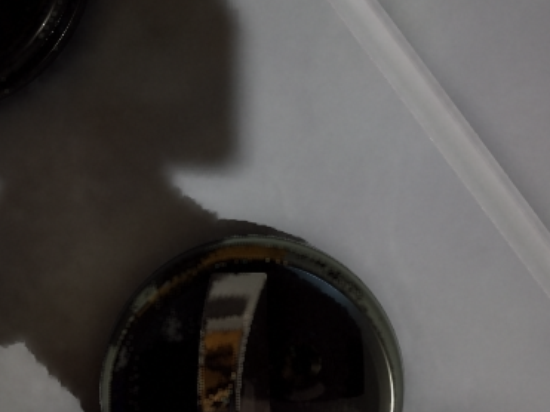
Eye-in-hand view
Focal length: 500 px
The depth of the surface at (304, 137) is 10 centimeters.
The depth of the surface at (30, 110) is 10 centimeters.
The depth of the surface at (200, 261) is 10 centimeters.
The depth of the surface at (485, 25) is 12 centimeters.
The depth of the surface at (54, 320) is 11 centimeters.
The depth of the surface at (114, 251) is 11 centimeters.
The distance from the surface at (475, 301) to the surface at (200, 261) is 6 centimeters.
